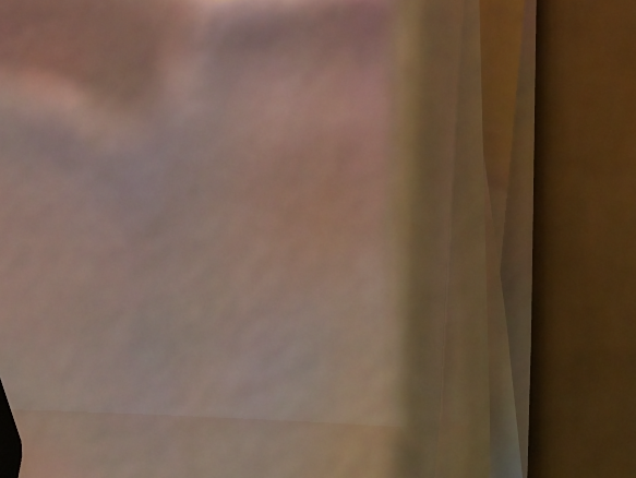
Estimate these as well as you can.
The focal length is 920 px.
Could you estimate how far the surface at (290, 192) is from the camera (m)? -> 0.140m.
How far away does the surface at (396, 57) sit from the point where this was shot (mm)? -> 133mm.
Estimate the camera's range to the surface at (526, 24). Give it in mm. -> 169mm.
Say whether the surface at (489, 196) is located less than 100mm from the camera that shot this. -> No.
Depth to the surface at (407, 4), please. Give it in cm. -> 13.2cm.
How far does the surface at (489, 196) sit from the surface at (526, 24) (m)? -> 0.033m.
